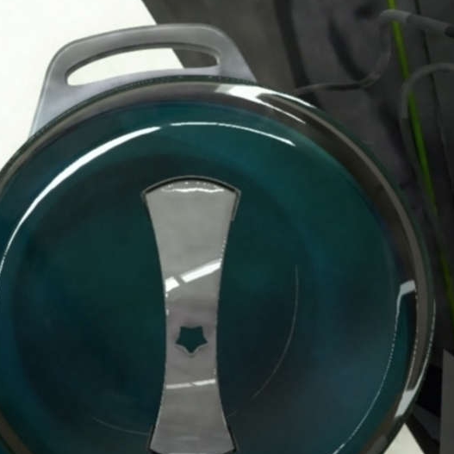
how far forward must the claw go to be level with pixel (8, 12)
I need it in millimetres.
Close to 138 mm.

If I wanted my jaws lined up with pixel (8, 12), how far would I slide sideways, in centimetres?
That's 6 cm to the left.

